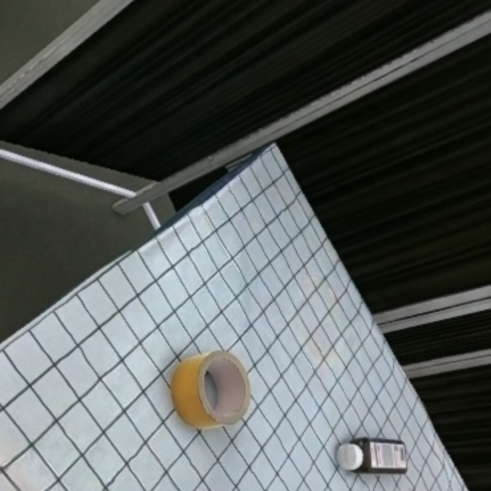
will need to grip the yellow tape roll seen at (227, 410), how wide is it
(Unit: inches)
Around 4.2 inches, I'd say.
